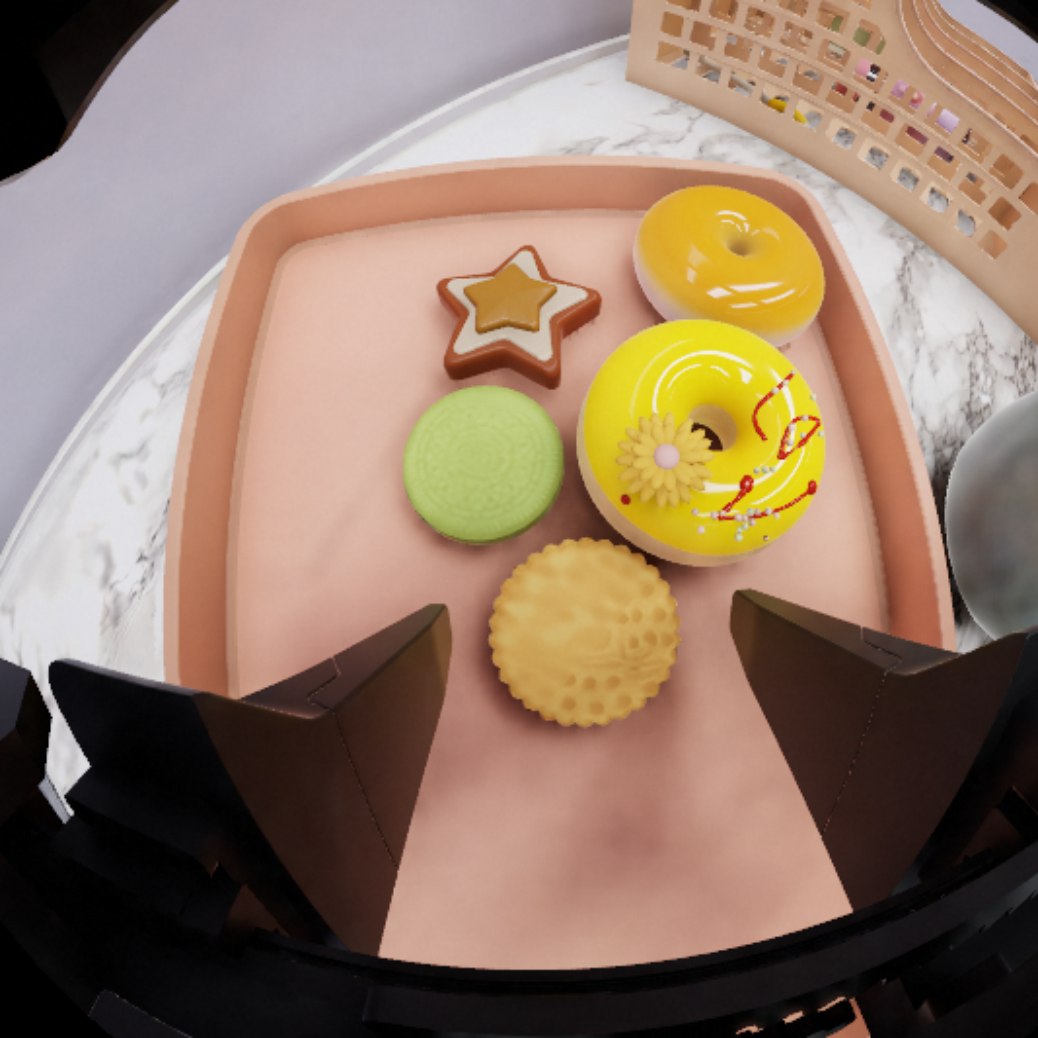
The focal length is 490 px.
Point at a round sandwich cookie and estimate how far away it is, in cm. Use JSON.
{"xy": [614, 616], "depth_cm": 11.7}
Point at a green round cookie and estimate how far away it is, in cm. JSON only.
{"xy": [485, 468], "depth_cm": 13.2}
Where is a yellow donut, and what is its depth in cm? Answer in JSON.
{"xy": [770, 487], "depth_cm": 10.8}
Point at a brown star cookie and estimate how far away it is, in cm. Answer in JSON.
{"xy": [519, 293], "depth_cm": 13.9}
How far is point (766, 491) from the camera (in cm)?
10.7
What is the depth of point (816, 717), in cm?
7.0
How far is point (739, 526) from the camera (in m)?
0.106
